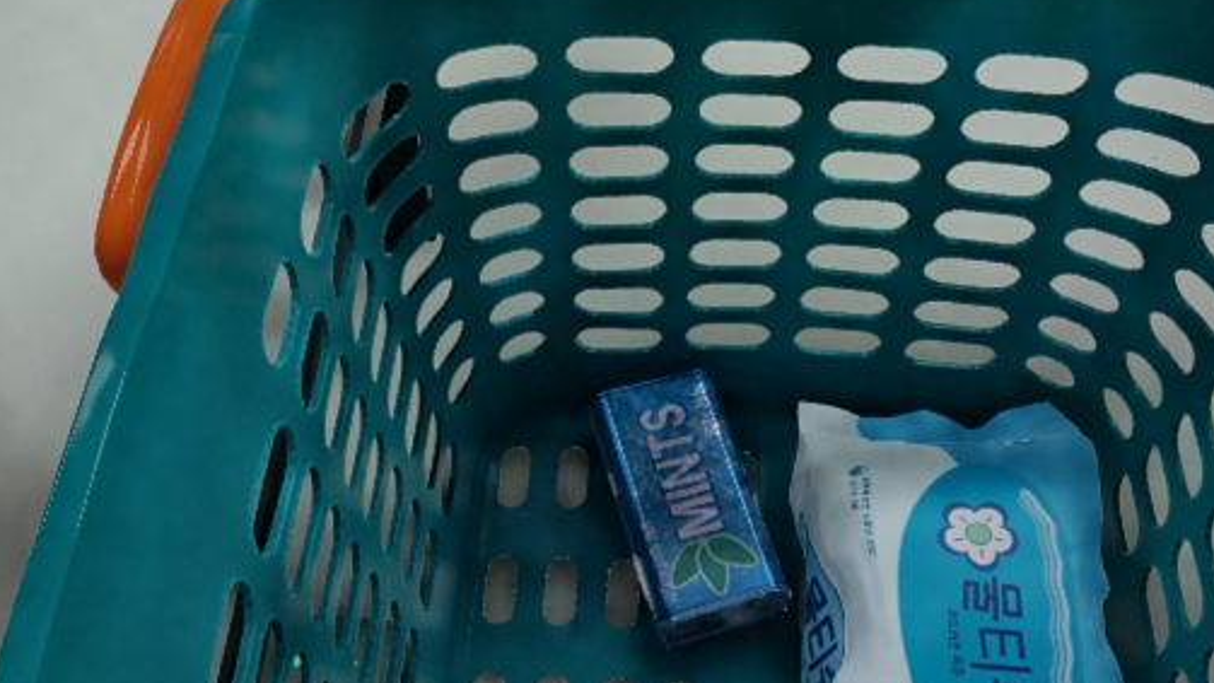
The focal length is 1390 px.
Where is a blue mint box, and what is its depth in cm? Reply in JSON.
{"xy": [693, 556], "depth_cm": 39.6}
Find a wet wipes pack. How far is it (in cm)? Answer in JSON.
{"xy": [1010, 657], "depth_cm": 34.2}
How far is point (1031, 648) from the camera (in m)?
0.34
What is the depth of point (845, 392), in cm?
44.3
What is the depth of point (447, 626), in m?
0.40
